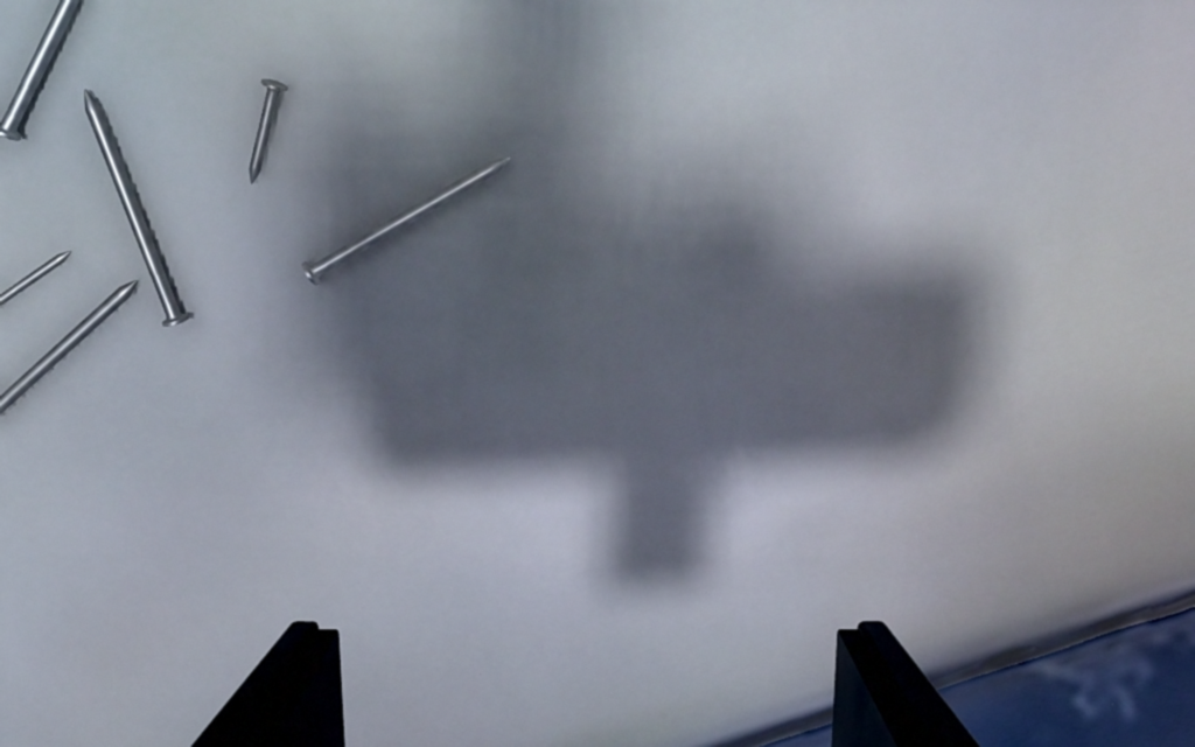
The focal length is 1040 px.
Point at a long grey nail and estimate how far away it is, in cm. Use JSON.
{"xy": [110, 161], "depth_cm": 24.5}
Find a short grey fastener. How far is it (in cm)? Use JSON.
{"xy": [265, 114], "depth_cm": 24.5}
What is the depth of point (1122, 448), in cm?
30.5
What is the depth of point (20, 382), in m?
0.26
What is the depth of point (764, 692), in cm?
32.1
